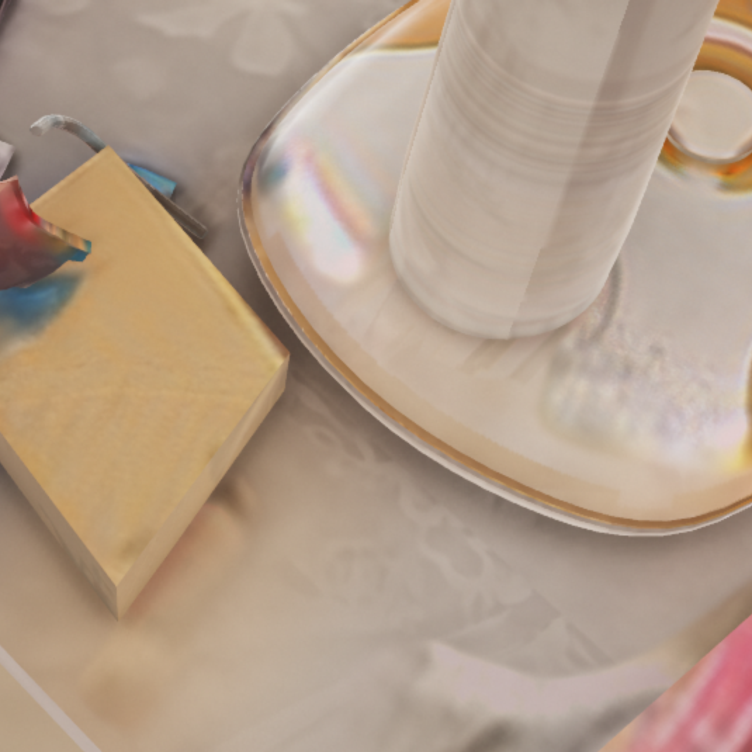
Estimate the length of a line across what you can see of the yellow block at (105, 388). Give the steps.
Real size ≈ 9.9 cm
Endpoints: (3, 466), (235, 289)
Apparent size = √((235 − 3)² + (466 − 289)²) = 292 px
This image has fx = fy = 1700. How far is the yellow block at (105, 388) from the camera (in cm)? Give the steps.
Distance = focal length × real size ÷ apparent size = 1700 × 9.9 ÷ 292 = 57.6 cm
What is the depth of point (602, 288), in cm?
56.9
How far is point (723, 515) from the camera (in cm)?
56.6
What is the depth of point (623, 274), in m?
0.572
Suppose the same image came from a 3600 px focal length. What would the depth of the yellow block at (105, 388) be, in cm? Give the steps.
Distance = focal length × real size ÷ apparent size = 3600 × 9.9 ÷ 292 = 122.1 cm
